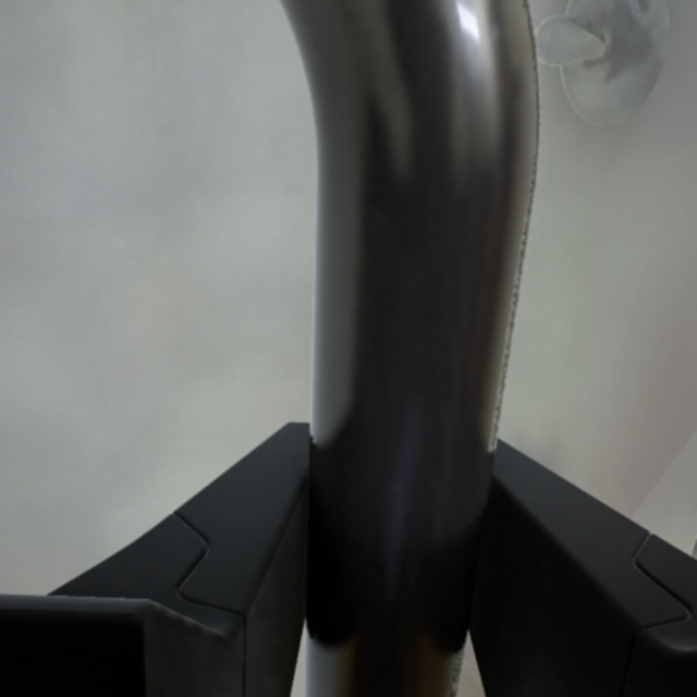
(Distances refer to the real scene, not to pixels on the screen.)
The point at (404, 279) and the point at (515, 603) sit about 0.036 metres from each other.
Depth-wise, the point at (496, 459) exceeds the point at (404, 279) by 0.029 metres.
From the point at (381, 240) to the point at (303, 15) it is 0.018 metres.
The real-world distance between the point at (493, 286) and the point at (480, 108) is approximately 0.015 metres.
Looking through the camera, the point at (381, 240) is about 0.065 metres away.
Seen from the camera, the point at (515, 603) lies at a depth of 0.081 metres.
